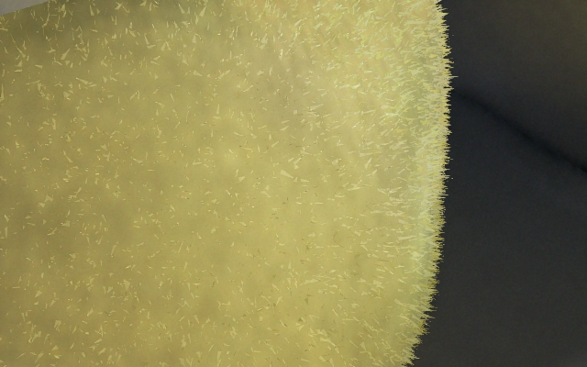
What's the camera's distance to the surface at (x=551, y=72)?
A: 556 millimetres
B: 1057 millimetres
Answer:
A
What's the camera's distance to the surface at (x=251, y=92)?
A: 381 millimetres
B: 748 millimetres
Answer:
A
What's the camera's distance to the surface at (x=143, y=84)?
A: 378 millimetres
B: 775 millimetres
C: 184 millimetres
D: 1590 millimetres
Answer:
A
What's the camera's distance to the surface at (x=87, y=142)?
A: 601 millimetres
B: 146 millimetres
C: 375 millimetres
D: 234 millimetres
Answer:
C
